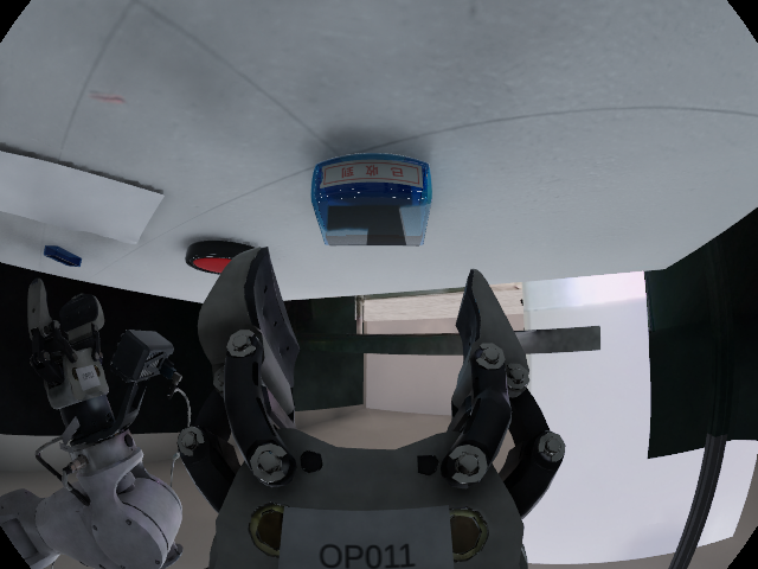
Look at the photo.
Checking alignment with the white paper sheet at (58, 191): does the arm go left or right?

Left.

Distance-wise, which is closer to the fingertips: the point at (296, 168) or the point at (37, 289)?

The point at (296, 168).

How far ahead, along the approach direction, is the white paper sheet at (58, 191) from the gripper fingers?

0.008 metres.

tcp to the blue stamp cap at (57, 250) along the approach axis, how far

0.051 metres.

